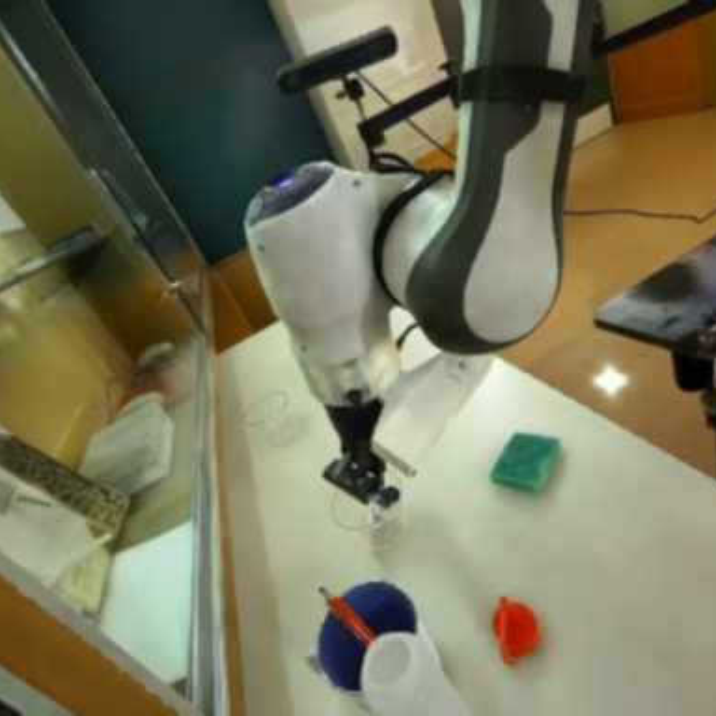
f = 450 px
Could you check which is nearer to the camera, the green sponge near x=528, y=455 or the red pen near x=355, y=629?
the red pen
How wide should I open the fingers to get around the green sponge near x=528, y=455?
roughly 2.4 inches
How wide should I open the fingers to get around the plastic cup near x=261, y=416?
roughly 2.9 inches
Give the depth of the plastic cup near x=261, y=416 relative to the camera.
roughly 35.8 inches
